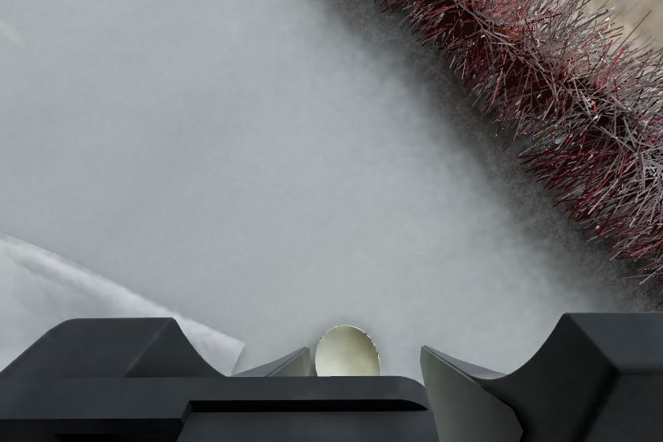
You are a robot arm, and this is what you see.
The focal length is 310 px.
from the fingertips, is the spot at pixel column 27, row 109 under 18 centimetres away No.
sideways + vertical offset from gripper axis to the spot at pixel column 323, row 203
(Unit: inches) Left 1.0 inches and up 1.9 inches.
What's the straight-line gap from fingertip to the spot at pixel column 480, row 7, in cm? 21.6 centimetres.
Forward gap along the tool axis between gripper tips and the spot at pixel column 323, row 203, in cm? 7.4 centimetres.
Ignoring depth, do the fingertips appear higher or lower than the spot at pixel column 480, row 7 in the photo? Lower.
